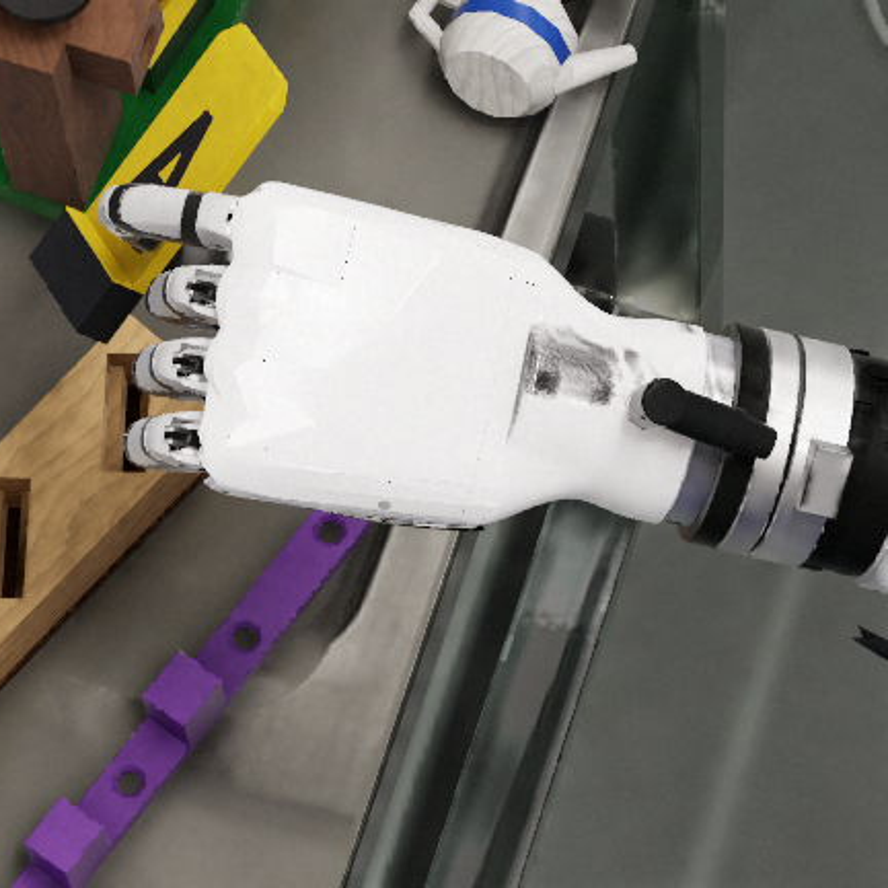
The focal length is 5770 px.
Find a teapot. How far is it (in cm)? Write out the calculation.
Position in the image: (486, 70)
Edges: (438, 58), (636, 58)
Span in the image = 636 − 438 = 198 px
Actual span ≈ 6.1 cm
Depth = focal length × actual span ÷ span in the image = 5770 × 6.1 ÷ 198 = 177.8 cm
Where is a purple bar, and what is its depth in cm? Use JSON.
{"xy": [54, 852], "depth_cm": 168.2}
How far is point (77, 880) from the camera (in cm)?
169.4
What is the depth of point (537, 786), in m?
2.306
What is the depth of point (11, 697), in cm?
172.7
